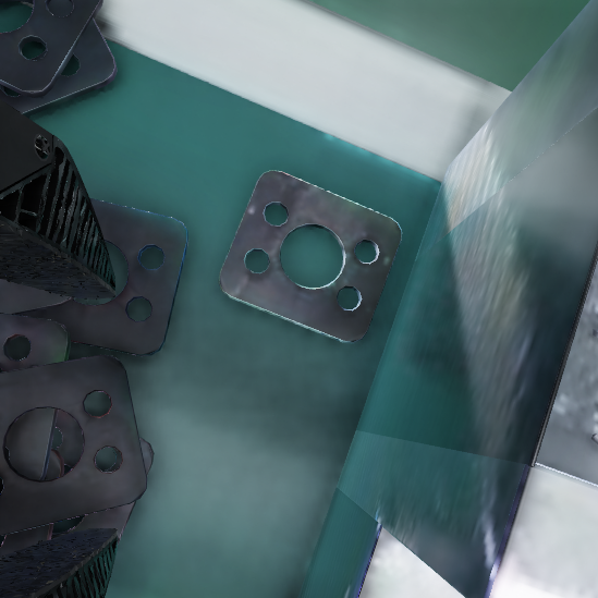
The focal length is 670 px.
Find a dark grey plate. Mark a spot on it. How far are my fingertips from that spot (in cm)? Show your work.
Where the fingertips would meet: pixel (111, 411), depth ~ 19.7 cm
Dark grey plate: pixel (21, 390), depth ~ 21.8 cm
Forward = object depth - fingertip depth = 21.8 - 19.7 = 2.1 cm
Right of the fingertips ~ -3.7 cm
Down from the fingertips ~ -0.5 cm
Straight-line distance = sqrt(forward**2 + right**2 + down**2) = sqrt(2.1**2 + (-3.7)**2 + (-0.5)**2) = 4.3 cm
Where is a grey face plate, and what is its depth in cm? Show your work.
Location: (374, 226)
Opposite edges: (237, 227), (384, 286)
Size in the image = sqrt((384 - 237)**2 + (286 - 227)**2) = 158 px
Actual size ~ 5.9 cm
Distance = focal length * actual size / size in the image = 670 * 5.9 / 158 = 25.0 cm
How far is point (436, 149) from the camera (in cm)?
26.3
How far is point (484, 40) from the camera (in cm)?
27.3
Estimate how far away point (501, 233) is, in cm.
15.6
